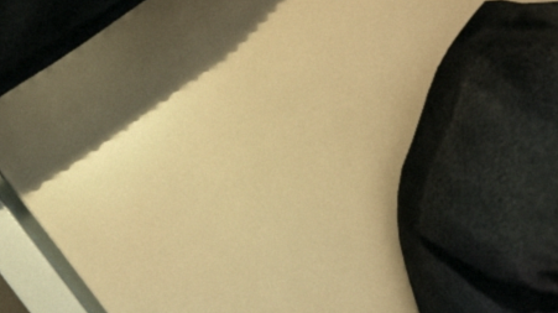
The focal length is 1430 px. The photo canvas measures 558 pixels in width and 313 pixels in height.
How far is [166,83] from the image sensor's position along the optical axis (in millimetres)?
595

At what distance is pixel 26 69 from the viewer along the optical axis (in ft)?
1.577

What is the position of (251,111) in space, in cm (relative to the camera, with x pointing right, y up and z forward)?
(-1.1, 1.9, 59.7)

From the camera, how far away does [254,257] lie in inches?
23.29

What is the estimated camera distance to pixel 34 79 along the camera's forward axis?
1.938ft

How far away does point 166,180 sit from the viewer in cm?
59.1

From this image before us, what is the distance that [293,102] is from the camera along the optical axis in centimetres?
59.9

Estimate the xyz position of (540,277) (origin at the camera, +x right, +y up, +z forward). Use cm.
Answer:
(9.4, -4.4, 52.5)

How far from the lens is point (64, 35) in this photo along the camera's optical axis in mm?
478

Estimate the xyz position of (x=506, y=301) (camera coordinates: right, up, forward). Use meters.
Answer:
(0.084, -0.053, 0.535)

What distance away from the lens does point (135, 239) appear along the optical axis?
588mm

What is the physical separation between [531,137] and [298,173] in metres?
0.113

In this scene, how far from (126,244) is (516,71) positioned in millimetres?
175

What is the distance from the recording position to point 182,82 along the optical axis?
23.46 inches
